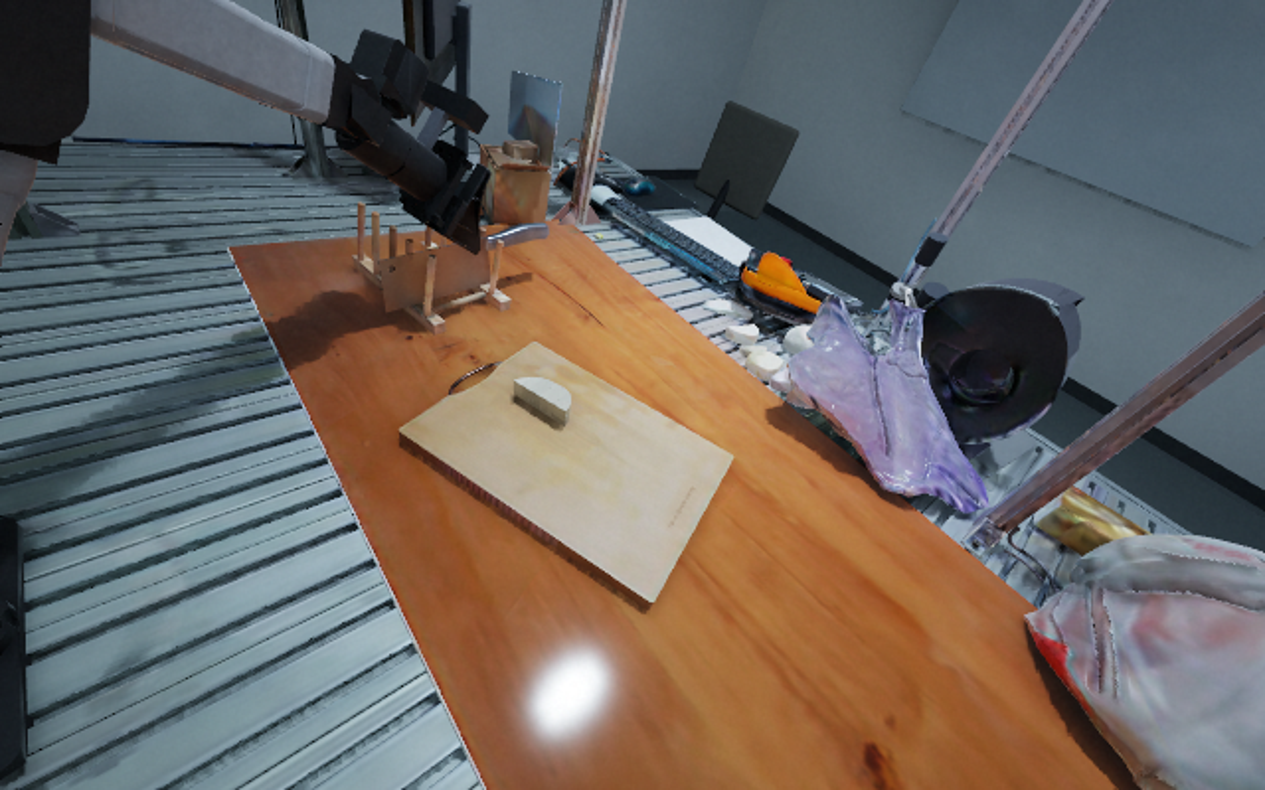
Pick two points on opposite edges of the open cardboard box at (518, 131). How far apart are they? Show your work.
Actual size ≈ 29.9 cm
Opposite edges: (508, 223), (526, 73)
Size in the image = √((526 − 508)² + (223 − 73)²) = 151 px
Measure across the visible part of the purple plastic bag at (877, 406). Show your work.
Actual size ≈ 29.1 cm
Opposite edges: (839, 296), (909, 497)
Size in the image = √((909 − 839)² + (497 − 296)²) = 213 px
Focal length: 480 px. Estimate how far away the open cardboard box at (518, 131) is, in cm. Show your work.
Depth = focal length × actual size / size in the image = 480 × 29.9 / 151 = 95.0 cm
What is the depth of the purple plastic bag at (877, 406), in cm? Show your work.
Depth = focal length × actual size / size in the image = 480 × 29.1 / 213 = 65.6 cm
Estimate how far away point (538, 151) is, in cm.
99.7
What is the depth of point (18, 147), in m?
0.25
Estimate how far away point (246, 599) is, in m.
0.40
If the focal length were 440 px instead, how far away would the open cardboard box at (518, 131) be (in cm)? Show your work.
Depth = focal length × actual size / size in the image = 440 × 29.9 / 151 = 87.1 cm
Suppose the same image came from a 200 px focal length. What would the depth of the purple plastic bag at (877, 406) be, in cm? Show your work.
Depth = focal length × actual size / size in the image = 200 × 29.1 / 213 = 27.3 cm
